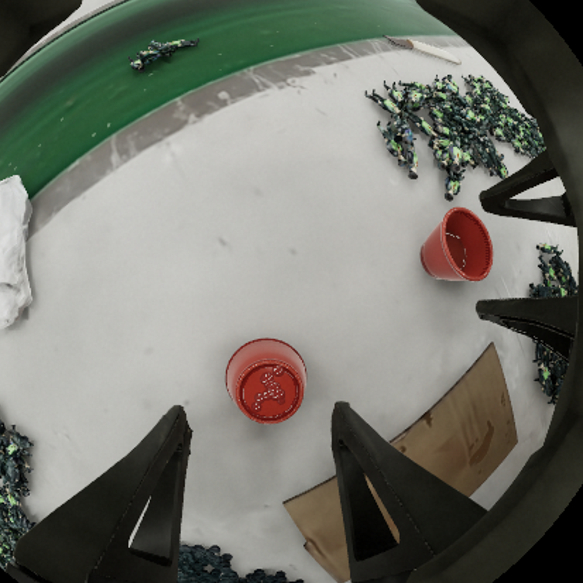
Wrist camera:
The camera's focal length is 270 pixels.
Q1. Does the direction the gripper faces take it within 3.5 cm of the upturned red cup at x=280, y=373?
Options: Yes | No
A1. Yes

Q2. Please report the left/right offset of the red cup at x=445, y=256 from the gripper.
Options: right by 8.8 cm | left by 8.8 cm
A2. right by 8.8 cm

Q3. Quick check: the spot at x=103, y=143 or the spot at x=236, y=194, which is closer to the claw?
Options: the spot at x=103, y=143 | the spot at x=236, y=194
A3. the spot at x=236, y=194

Q4. What distance lies between the spot at x=182, y=189 and the tips of the gripper?
Options: 17.8 cm | 12.0 cm
A4. 12.0 cm

